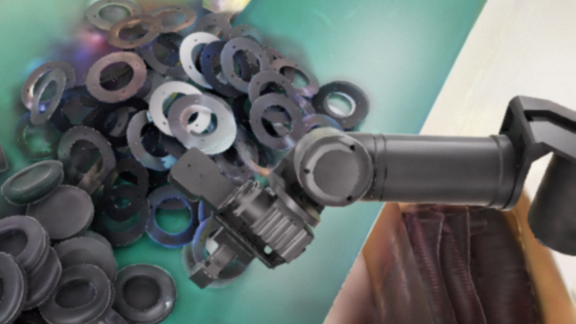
(1) please estimate depth for the flat ring at 100,94
Solution: 95.1 centimetres
(2) Measured side to side, is the flat ring at 100,94 larger than 4 centimetres?
Solution: yes
